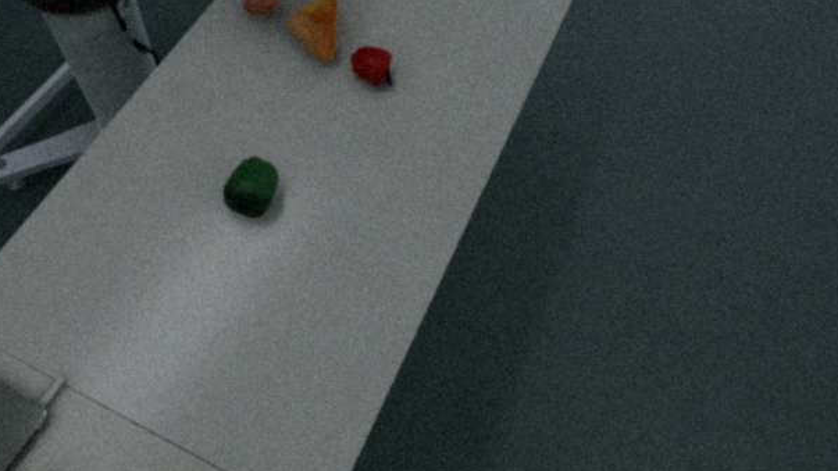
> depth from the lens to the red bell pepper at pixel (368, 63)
1.137m
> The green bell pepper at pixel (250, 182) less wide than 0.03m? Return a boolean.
false
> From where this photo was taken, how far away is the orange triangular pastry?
1.161m
